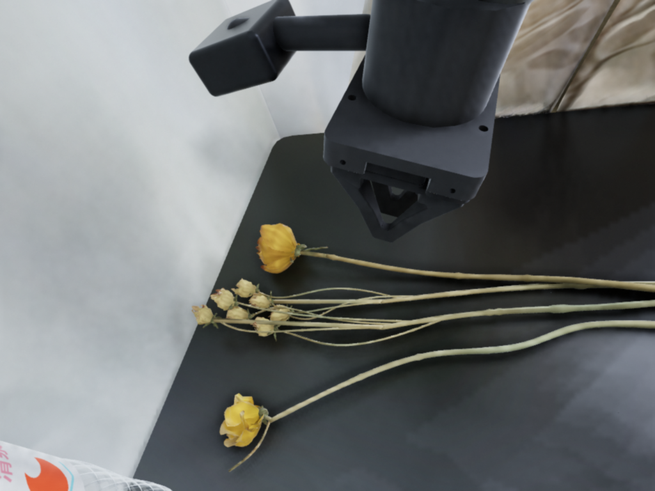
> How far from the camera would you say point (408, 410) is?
I'd estimate 9.3 inches.
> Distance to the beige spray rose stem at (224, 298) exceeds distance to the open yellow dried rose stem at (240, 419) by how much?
About 1.7 inches.
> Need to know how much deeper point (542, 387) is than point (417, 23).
The gap is 3.7 inches.
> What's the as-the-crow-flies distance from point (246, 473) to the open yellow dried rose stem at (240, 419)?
About 1.3 inches, straight-line.
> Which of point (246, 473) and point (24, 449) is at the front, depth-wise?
Point (24, 449) is closer.
